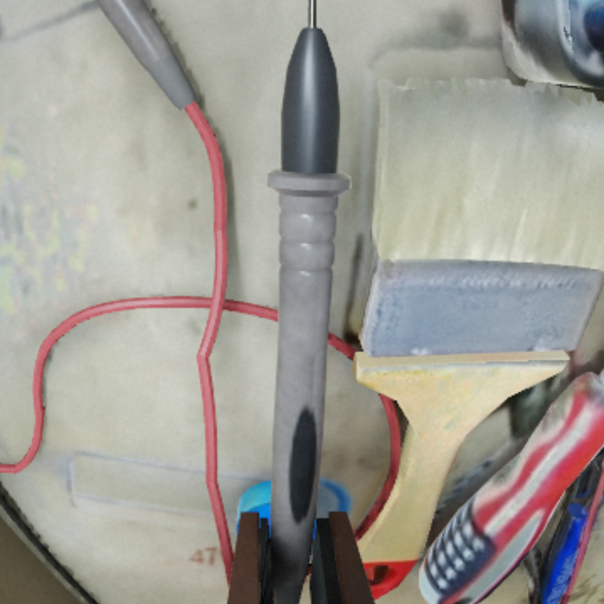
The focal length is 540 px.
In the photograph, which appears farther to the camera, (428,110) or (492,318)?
(492,318)

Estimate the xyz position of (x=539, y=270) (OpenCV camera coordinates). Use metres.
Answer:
(0.069, -0.011, 0.147)

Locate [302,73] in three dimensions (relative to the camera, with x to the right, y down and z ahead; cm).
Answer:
(0.1, -3.7, 8.2)

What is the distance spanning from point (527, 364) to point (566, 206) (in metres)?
0.051

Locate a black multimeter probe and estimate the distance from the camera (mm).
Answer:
(290, 524), 109 mm

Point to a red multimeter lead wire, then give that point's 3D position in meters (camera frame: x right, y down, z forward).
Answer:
(221, 241), at (-0.021, -0.017, 0.143)

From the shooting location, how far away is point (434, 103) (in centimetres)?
12.9

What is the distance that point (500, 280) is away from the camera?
5.81 inches

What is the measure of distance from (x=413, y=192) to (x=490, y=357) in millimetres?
60

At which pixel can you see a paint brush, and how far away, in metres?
(475, 254), 0.141 metres

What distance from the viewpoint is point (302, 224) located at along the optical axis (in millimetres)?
89

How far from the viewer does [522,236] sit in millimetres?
139

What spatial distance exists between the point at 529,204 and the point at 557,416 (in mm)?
76

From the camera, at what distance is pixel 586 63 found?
3.85 inches

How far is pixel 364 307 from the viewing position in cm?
16.2

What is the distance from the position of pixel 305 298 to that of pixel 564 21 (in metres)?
0.082

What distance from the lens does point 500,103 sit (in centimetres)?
13.0

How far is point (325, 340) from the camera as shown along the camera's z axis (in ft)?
0.324
